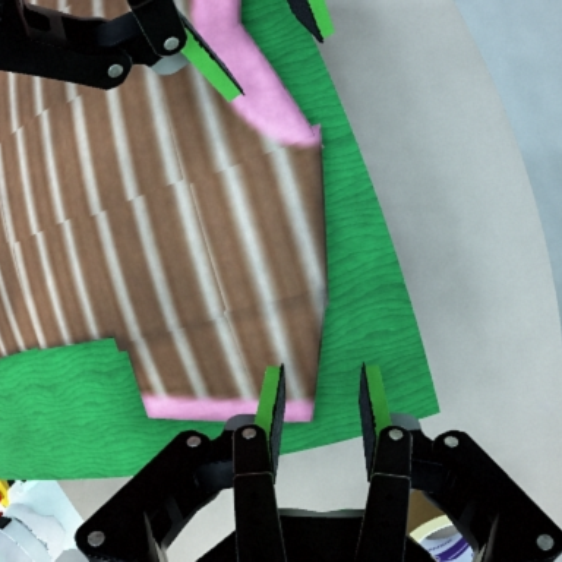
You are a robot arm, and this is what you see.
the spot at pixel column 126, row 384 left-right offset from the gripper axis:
left by 12.0 cm
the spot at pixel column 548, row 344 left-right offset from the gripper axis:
right by 20.0 cm
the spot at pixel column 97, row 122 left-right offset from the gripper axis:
left by 12.9 cm
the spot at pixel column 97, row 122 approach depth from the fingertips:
5.7 cm
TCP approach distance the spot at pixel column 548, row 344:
11.0 cm
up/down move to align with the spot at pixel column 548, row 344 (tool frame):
down by 4.6 cm
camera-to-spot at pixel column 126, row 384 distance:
21.2 cm
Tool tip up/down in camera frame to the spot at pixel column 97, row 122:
up
